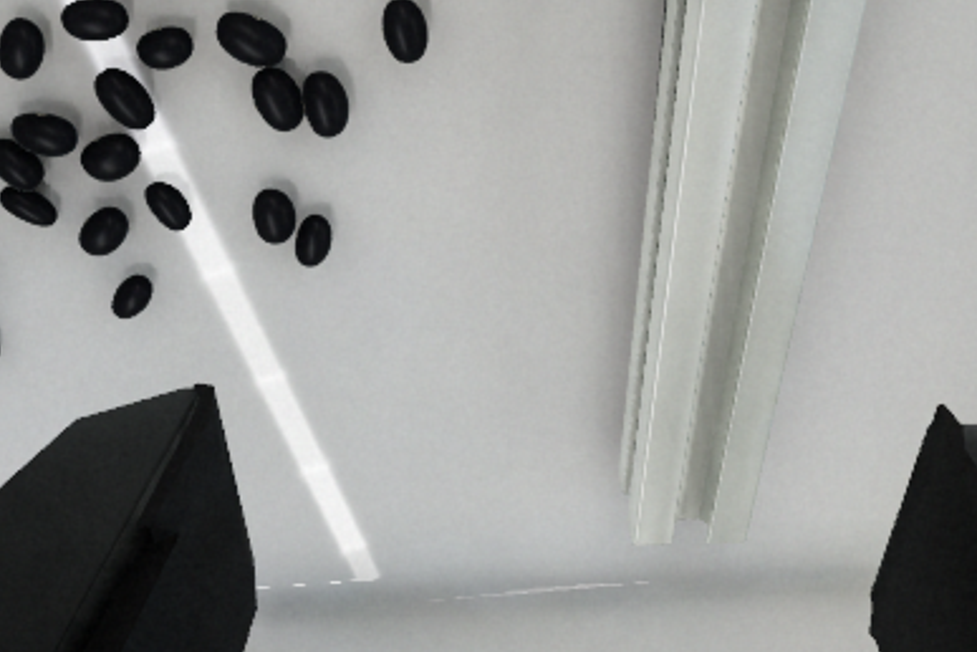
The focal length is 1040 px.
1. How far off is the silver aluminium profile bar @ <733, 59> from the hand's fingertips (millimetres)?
Roughly 69 mm.
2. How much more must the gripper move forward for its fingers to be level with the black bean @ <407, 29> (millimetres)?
Roughly 82 mm.
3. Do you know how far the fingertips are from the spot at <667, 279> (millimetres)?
Roughly 67 mm.
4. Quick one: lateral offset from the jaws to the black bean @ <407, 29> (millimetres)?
Left 19 mm.
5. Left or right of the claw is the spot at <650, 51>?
Right.
